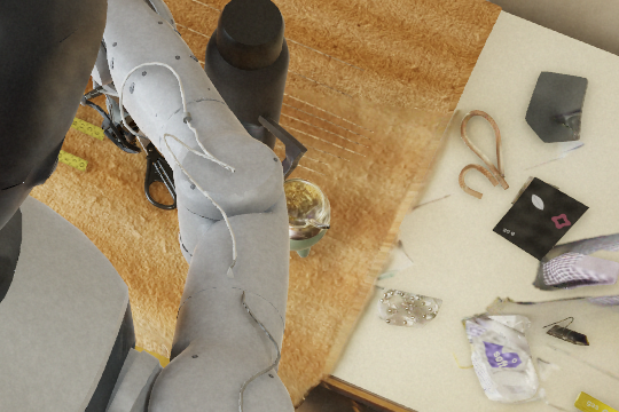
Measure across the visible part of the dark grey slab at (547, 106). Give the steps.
Real size ≈ 7.1 cm
Opposite edges: (528, 104), (582, 112)
Apparent size = √((582 − 528)² + (112 − 104)²) = 55 px
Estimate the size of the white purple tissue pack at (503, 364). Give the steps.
Real size ≈ 11.1 cm
Opposite edges: (490, 316), (514, 402)
Apparent size = √((514 − 490)² + (402 − 316)²) = 89 px
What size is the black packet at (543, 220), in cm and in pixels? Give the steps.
Real size ≈ 7.4 cm
Opposite edges: (517, 199), (562, 236)
Apparent size = √((562 − 517)² + (236 − 199)²) = 58 px
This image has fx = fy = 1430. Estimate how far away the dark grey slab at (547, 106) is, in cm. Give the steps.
Depth = focal length × real size / apparent size = 1430 × 7.1 / 55 = 184.6 cm
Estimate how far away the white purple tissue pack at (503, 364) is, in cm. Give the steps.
Depth = focal length × real size / apparent size = 1430 × 11.1 / 89 = 178.3 cm
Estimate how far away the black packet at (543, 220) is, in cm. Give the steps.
Depth = focal length × real size / apparent size = 1430 × 7.4 / 58 = 182.4 cm
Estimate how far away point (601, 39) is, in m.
1.99
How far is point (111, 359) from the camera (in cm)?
108.3
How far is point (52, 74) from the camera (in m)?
0.88
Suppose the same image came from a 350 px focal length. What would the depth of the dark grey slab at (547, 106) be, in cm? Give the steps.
Depth = focal length × real size / apparent size = 350 × 7.1 / 55 = 45.2 cm
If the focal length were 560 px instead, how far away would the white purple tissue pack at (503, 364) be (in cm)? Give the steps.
Depth = focal length × real size / apparent size = 560 × 11.1 / 89 = 69.8 cm
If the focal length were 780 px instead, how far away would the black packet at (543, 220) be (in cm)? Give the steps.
Depth = focal length × real size / apparent size = 780 × 7.4 / 58 = 99.5 cm
